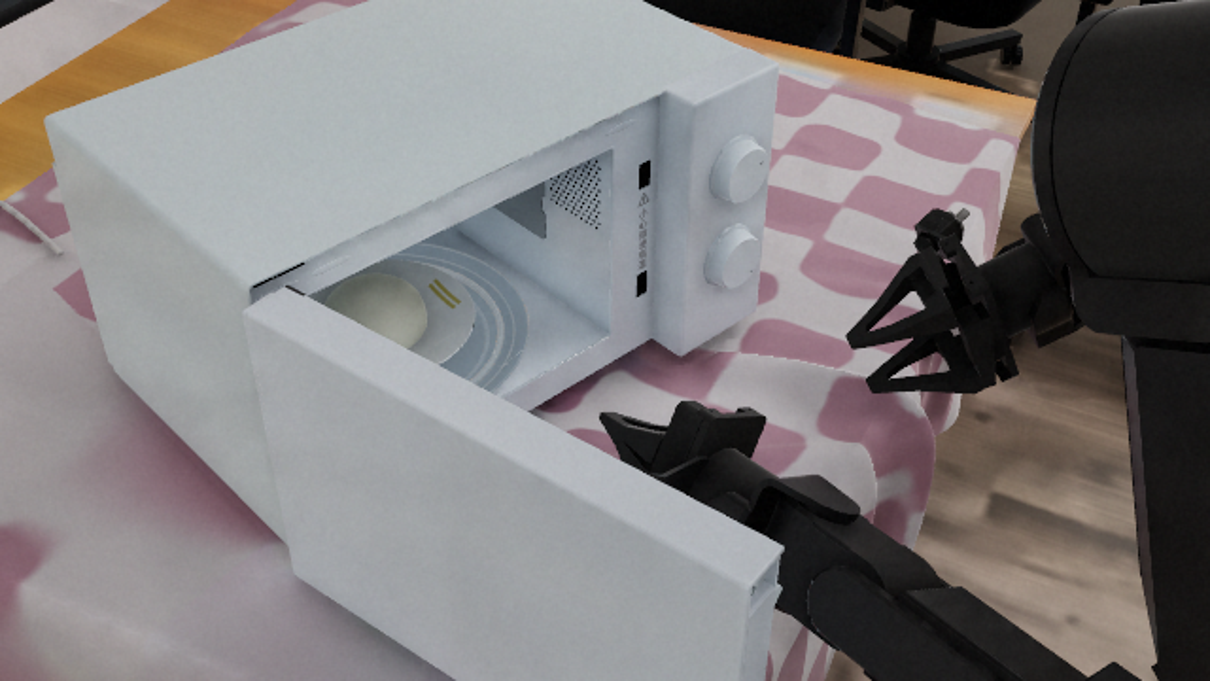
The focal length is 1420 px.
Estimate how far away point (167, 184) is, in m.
0.940
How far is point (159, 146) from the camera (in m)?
0.977
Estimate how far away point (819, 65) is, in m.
1.604
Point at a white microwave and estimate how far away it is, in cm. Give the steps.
Location: (522, 97)
Endpoints: (104, 345), (708, 338)
Span in the image = sqrt((708 - 104)^2 + (345 - 338)^2) = 604 px
Real span: about 48.1 cm
Distance from the camera = focal length * real span / span in the image = 1420 * 48.1 / 604 = 113.1 cm
